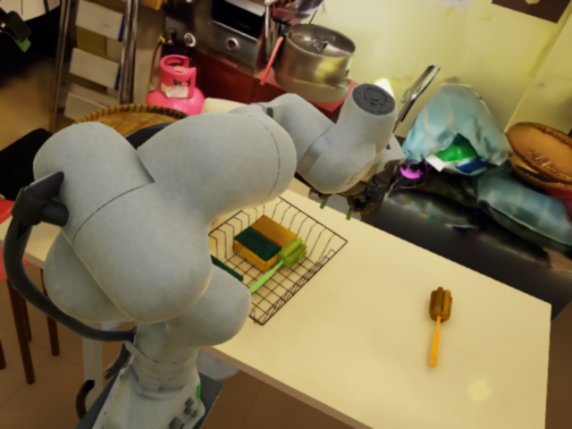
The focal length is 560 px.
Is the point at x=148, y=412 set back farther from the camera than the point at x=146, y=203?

yes

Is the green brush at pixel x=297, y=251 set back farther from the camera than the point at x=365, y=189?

yes

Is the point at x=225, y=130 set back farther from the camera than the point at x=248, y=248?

no

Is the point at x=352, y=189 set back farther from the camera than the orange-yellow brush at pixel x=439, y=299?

no

